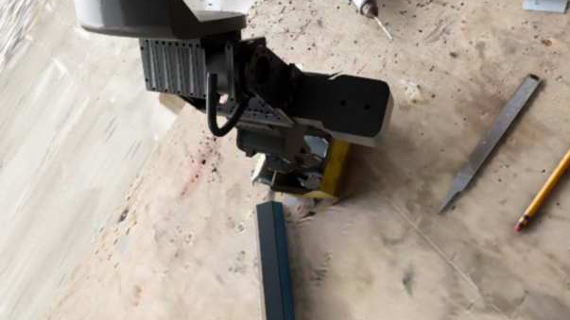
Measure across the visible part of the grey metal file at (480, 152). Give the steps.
Actual size ≈ 19.2 cm
Opposite edges: (437, 214), (535, 75)
Size in pixels = √((535 − 437)² + (214 − 75)²) = 170 px
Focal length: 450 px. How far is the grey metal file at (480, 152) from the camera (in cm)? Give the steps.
Distance = focal length × actual size / size in pixels = 450 × 19.2 / 170 = 50.8 cm
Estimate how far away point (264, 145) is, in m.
0.427
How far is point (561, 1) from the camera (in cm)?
52.0
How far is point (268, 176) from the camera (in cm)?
54.9
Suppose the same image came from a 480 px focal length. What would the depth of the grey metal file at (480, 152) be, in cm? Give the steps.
Distance = focal length × actual size / size in pixels = 480 × 19.2 / 170 = 54.2 cm
